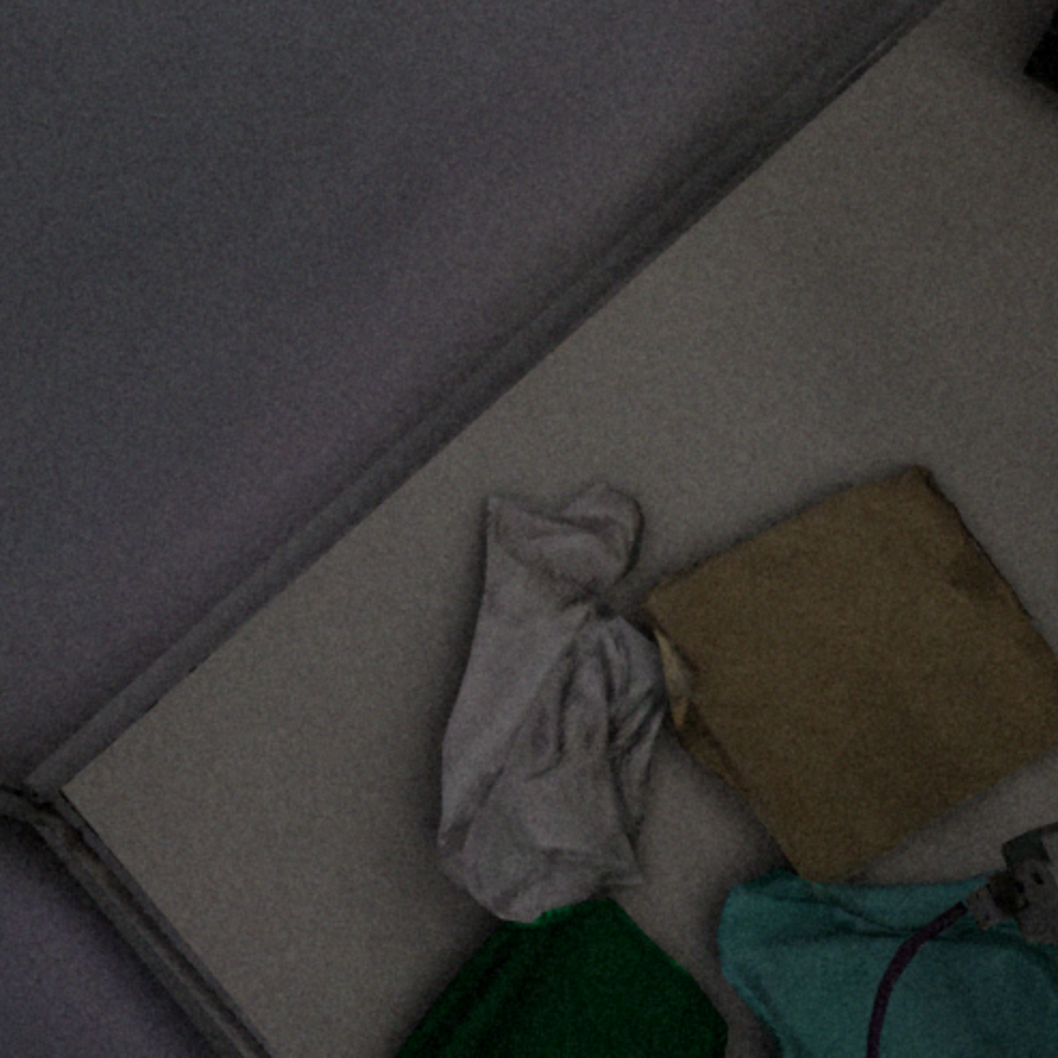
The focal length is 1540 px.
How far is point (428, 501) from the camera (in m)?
1.061
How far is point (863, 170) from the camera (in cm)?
114.6
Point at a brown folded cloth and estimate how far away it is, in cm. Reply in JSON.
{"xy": [829, 644], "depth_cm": 100.7}
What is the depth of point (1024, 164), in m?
1.148
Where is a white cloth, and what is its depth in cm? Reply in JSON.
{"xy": [531, 711], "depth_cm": 98.1}
